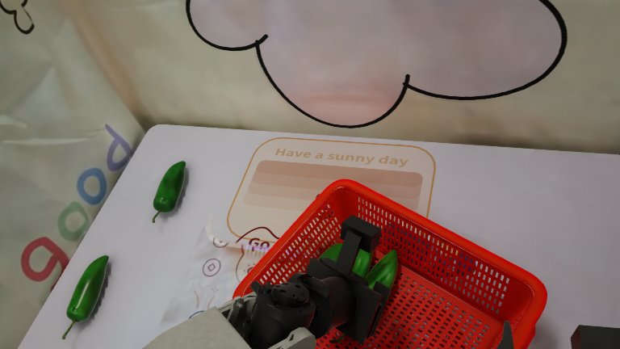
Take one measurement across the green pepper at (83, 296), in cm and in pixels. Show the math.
Actual size: about 4.1 cm
Endpoints: (73, 292), (96, 302)
Size in pixels = sqrt((96 - 73)^2 + (302 - 292)^2) = 25 px
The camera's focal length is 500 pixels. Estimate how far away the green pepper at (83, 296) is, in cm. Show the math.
Depth = focal length * actual size / size in pixels = 500 * 4.1 / 25 = 82.0 cm
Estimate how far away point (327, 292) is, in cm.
54.4
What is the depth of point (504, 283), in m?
0.65
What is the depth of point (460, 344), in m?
0.69
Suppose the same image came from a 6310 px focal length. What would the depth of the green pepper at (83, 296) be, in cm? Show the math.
Depth = focal length * actual size / size in pixels = 6310 * 4.1 / 25 = 1034.8 cm
